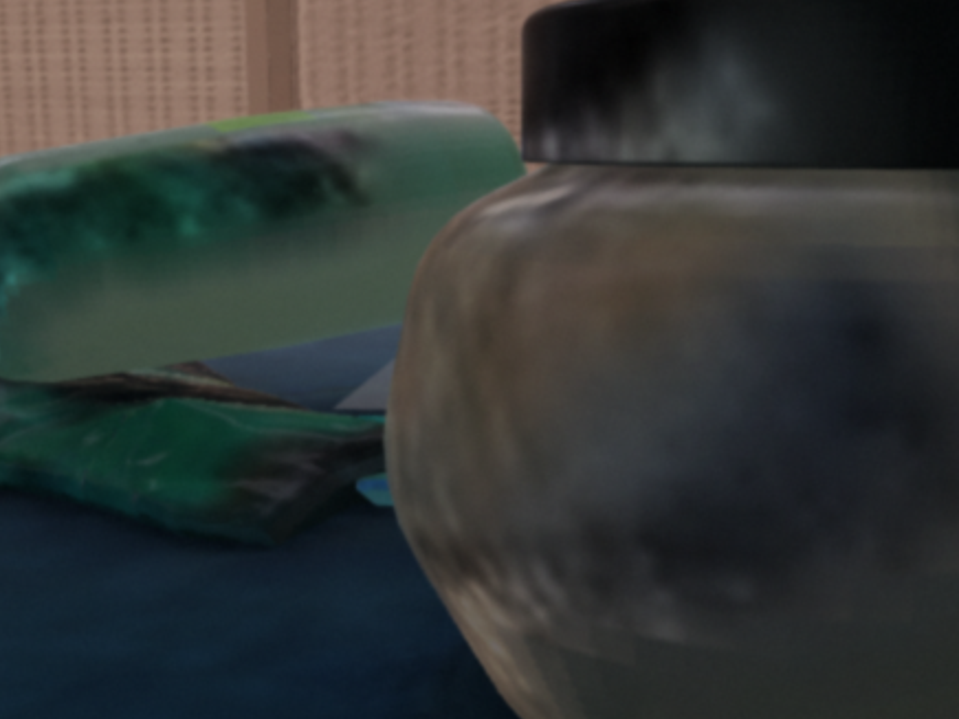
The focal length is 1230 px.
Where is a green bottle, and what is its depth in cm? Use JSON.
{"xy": [51, 273], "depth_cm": 24.8}
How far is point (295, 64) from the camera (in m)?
1.46
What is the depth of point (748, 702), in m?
0.11
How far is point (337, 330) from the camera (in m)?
0.30
